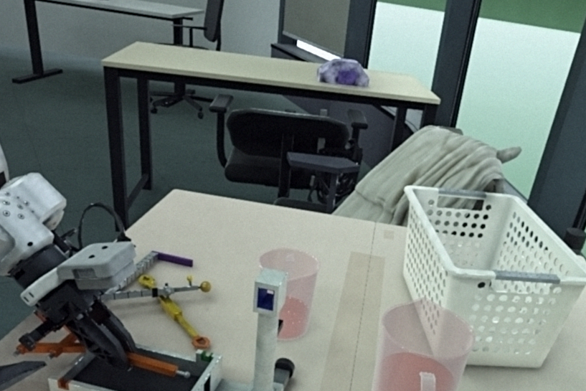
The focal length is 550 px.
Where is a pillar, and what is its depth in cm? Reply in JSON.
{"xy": [267, 335], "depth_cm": 49.6}
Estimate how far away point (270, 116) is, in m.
1.910
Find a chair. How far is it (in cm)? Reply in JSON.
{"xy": [300, 160], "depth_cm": 176.8}
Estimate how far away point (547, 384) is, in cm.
67.5
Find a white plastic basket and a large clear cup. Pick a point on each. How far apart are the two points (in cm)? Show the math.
White plastic basket: at (500, 348), depth ≈ 67.5 cm
Large clear cup: at (428, 351), depth ≈ 60.4 cm
Gap in the image plane ≈ 10.0 cm
Depth gap = 67.5 − 60.4 = 7.1 cm
Straight-line distance = √(gap in the image plane² + depth gap²) = √(10.0² + 7.1²) = 12.3 cm
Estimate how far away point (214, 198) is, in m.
1.054
